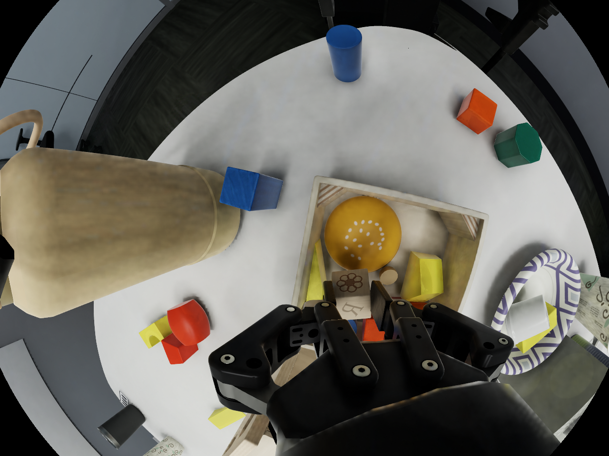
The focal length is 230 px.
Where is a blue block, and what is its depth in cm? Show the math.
Pixel: (246, 188)
Opposite edges: (246, 210), (255, 172)
Size in pixels = sqrt((255 - 246)**2 + (210 - 172)**2) = 39 px
Physical size ~ 2.9 cm
Depth = focal length * physical size / size in pixels = 230 * 2.9 / 39 = 17.1 cm
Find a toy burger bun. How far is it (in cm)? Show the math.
Pixel: (358, 220)
Opposite edges: (324, 229), (401, 238)
Size in pixels = sqrt((401 - 324)**2 + (238 - 229)**2) = 78 px
Physical size ~ 7.1 cm
Depth = focal length * physical size / size in pixels = 230 * 7.1 / 78 = 20.9 cm
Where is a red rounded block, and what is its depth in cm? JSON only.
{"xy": [189, 332], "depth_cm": 22.0}
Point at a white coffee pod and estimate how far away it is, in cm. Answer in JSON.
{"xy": [519, 326], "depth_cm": 13.9}
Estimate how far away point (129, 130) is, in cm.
117.5
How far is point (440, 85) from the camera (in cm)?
17.5
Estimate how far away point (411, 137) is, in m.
0.190
